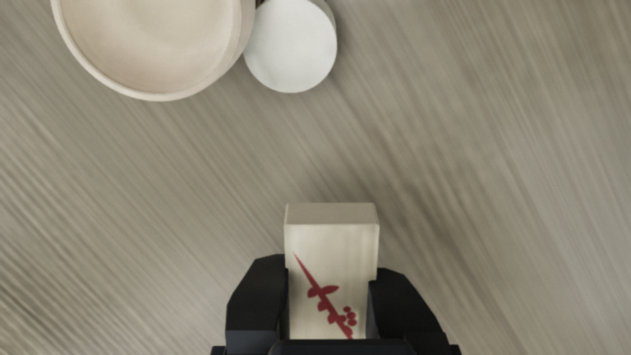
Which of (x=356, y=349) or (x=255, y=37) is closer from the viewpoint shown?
(x=356, y=349)

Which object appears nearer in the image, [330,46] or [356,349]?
[356,349]

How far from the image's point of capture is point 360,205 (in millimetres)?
161

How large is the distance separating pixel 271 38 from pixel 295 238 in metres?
0.06

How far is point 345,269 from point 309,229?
0.02 meters

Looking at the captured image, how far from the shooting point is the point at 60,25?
123 millimetres

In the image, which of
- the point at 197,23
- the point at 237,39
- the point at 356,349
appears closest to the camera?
the point at 356,349

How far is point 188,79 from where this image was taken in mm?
137

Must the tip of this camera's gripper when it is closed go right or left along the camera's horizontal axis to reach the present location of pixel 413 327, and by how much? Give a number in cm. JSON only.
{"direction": "right", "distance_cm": 2.1}

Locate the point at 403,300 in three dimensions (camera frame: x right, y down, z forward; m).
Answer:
(0.026, 0.036, 0.146)

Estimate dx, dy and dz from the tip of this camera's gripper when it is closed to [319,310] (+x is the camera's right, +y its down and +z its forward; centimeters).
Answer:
(-0.4, 0.5, -0.8)

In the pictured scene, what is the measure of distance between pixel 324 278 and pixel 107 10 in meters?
0.10

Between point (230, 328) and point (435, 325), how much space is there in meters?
0.06

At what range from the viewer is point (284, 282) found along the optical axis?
5.78 inches

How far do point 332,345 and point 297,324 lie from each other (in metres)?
0.07

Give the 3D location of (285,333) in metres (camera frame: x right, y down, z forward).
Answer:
(-0.008, 0.043, 0.137)

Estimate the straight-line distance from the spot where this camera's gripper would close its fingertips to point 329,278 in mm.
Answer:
15

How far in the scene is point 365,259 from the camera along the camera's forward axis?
0.507ft

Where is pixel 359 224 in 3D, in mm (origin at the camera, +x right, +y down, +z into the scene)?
(13, 14, 150)

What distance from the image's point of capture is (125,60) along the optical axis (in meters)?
0.14

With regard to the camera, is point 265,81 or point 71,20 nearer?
point 71,20

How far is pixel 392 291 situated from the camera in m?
0.15

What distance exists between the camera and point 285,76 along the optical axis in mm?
155

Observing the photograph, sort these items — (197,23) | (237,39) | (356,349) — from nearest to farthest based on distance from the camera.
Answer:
(356,349) < (237,39) < (197,23)

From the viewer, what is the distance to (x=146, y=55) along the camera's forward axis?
144 mm
